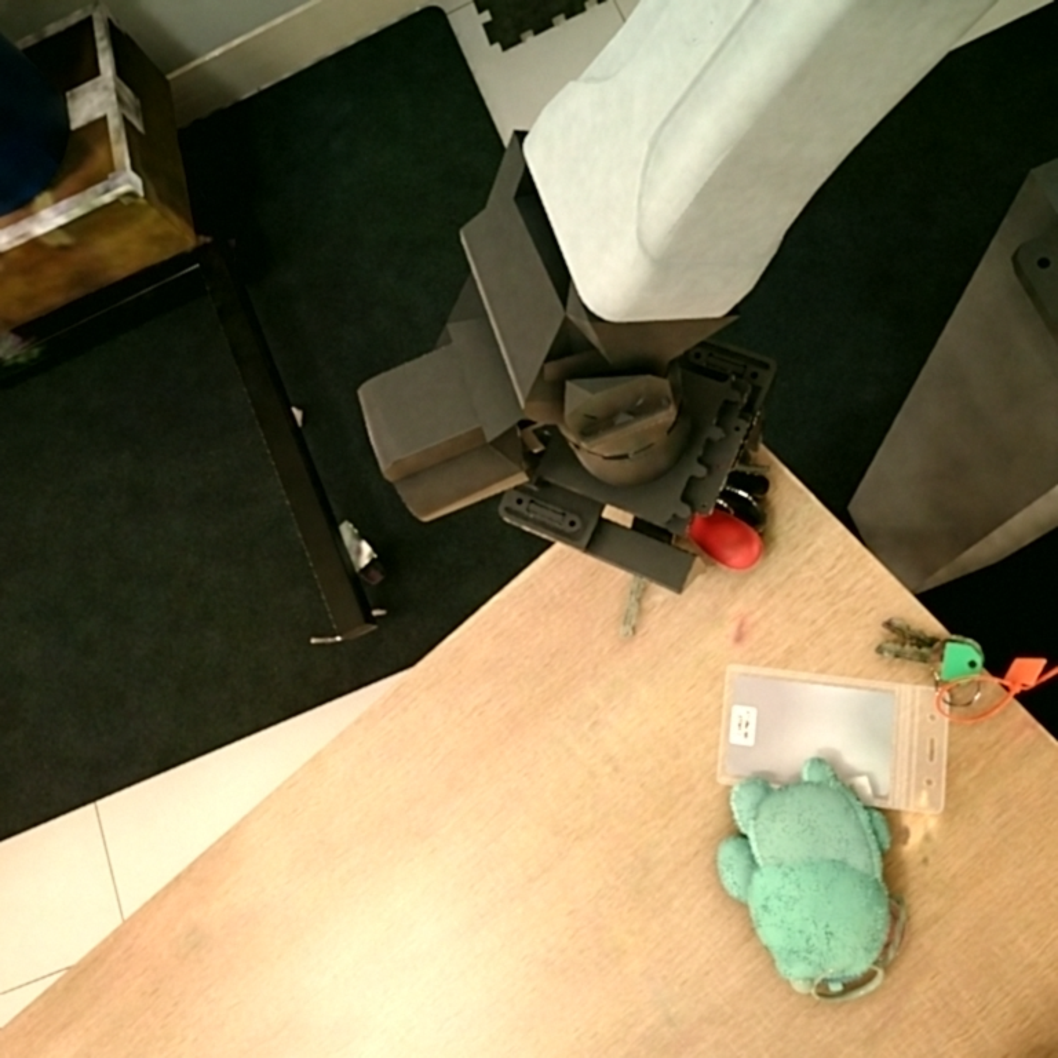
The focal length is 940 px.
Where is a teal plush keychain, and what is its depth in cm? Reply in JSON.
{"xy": [798, 900], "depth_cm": 46.4}
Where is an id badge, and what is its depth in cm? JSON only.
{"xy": [893, 721], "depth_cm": 50.8}
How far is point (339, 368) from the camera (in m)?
1.476
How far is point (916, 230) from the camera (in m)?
1.329
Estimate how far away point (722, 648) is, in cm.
53.6
